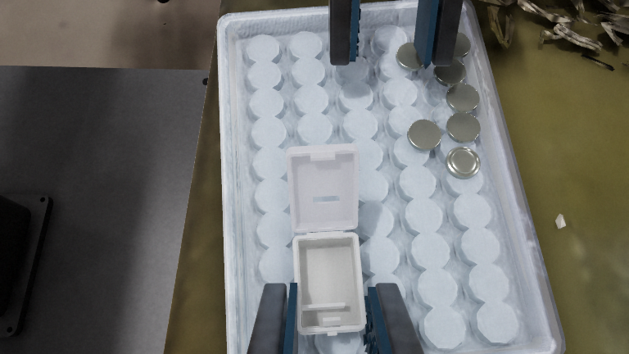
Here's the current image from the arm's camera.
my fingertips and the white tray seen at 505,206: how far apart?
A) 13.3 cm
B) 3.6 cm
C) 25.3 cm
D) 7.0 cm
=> D
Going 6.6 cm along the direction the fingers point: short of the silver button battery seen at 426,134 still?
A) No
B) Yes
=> A
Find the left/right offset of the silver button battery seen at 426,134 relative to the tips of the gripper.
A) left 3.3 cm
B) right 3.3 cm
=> B
